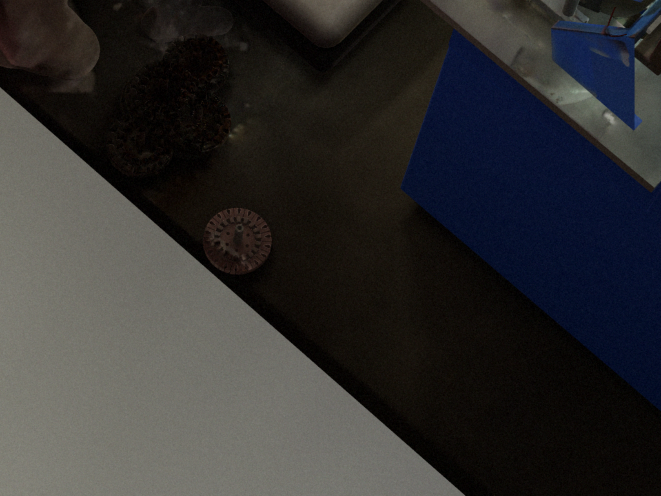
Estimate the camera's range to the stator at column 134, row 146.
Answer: The stator at column 134, row 146 sits 432 centimetres from the camera.
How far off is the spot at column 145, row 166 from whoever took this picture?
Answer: From the lens, the spot at column 145, row 166 is about 431 centimetres away.
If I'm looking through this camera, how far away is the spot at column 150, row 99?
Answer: The range from the camera to the spot at column 150, row 99 is 433 centimetres.
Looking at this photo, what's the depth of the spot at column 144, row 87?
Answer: The camera is separated from the spot at column 144, row 87 by 433 centimetres.
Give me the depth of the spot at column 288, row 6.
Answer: Measured from the camera, the spot at column 288, row 6 is 431 centimetres away.
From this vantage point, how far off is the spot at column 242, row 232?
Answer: The depth of the spot at column 242, row 232 is 423 centimetres.
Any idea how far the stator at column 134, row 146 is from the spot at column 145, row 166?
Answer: As the crow flies, the stator at column 134, row 146 to the spot at column 145, row 166 is 5 centimetres.
